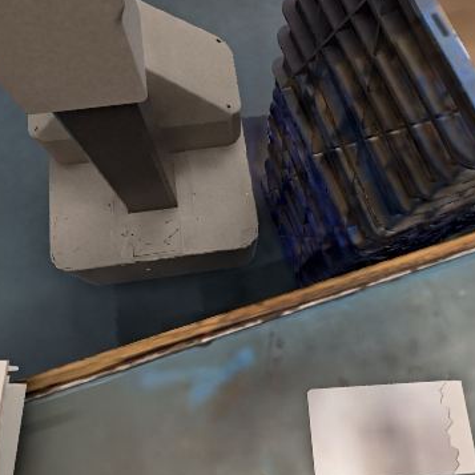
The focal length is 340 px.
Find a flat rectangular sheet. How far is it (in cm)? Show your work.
Pixel: (394, 411)
Edge pixels: (311, 436), (469, 425)
Size in the image = √((469 - 311)² + (436 - 425)²) = 158 px
True size ≈ 9.3 cm
Distance = focal length · true size / size in the image = 340 · 9.3 / 158 = 20.0 cm
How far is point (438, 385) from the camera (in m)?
0.205
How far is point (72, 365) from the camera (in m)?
0.207
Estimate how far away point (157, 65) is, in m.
0.676
